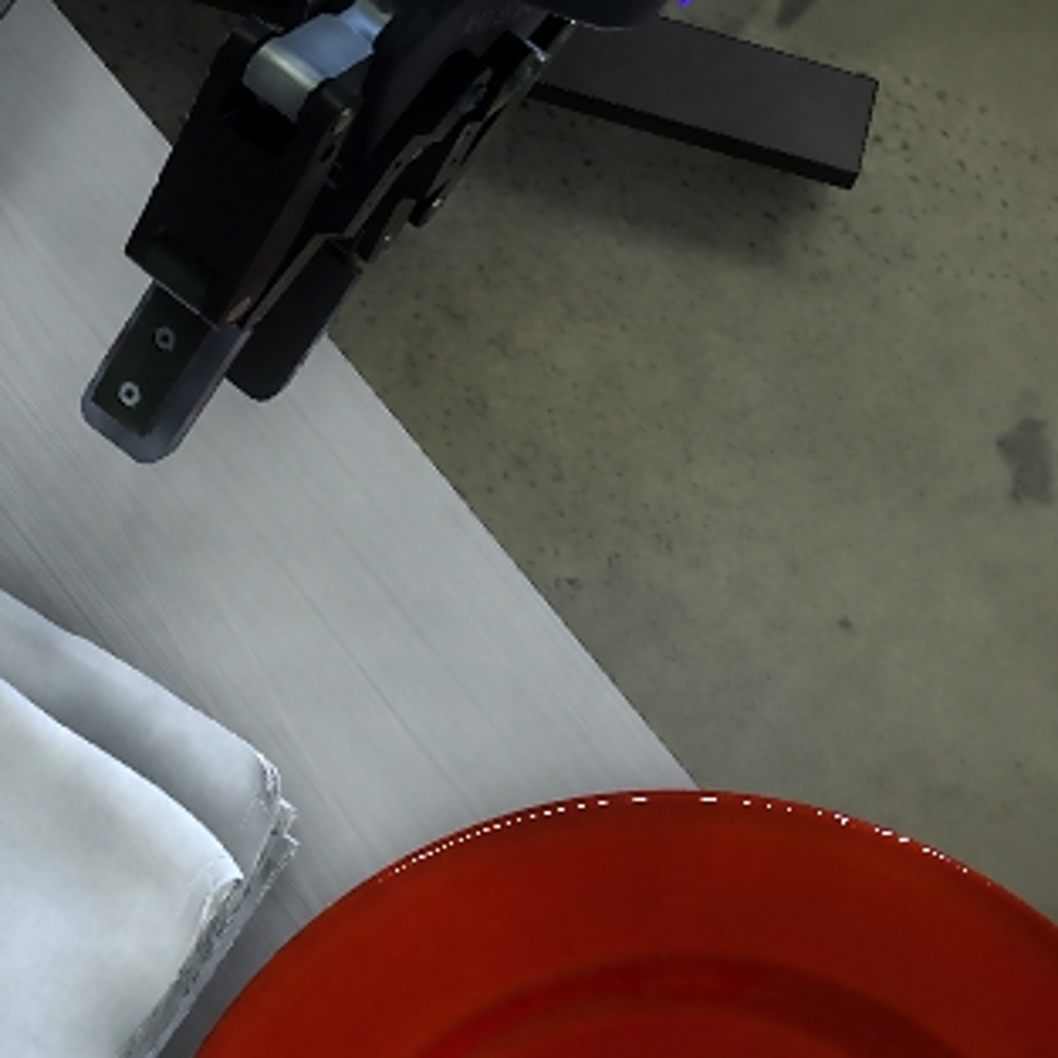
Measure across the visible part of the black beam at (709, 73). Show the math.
Real size ≈ 7.2 cm
Edges: (689, 145), (721, 33)
Apparent size = √((721 − 689)² + (145 − 33)²) = 116 px
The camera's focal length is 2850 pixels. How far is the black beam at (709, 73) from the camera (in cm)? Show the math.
Depth = focal length × real size / apparent size = 2850 × 7.2 / 116 = 176.9 cm
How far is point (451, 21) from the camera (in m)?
0.53
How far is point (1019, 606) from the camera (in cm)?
168.7
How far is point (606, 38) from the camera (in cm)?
171.8
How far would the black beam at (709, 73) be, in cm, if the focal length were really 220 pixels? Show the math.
Depth = focal length × real size / apparent size = 220 × 7.2 / 116 = 13.7 cm
